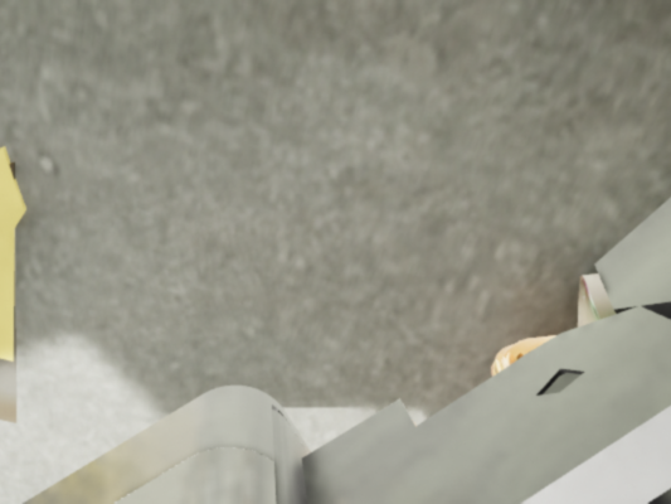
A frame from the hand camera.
Operator: What depth does the camera see the spot at pixel 241,397 at, in cm? Roughly is fine.
Robot: Looks like 7 centimeters.
Operator: Say the depth of the spot at pixel 322,471. Answer in cm. Roughly is fine.
Robot: Close to 6 centimeters.
Operator: What depth does the camera see the spot at pixel 567,349 at, in cm? Roughly is fine.
Robot: Somewhere near 6 centimeters.
Operator: I'd like the distance from the camera to the spot at pixel 457,406. Answer in cm. Roughly is fine.
Robot: About 6 centimeters.
Operator: what is distance of the spot at pixel 310,492 to the camera
Answer in cm. Roughly is fine.
Robot: The depth is 6 centimeters.
Operator: Depth estimate for the spot at pixel 286,468, please. Answer in cm. Roughly is fine.
Robot: Looks like 6 centimeters.
Operator: dist the spot at pixel 286,468 to the spot at pixel 241,397, in cm? Roughly is fine.
Robot: About 1 centimeter apart.
Operator: What distance separates the spot at pixel 251,416 from the camera, in cm? Roughly is fine.
Robot: The camera is 7 centimeters from the spot at pixel 251,416.
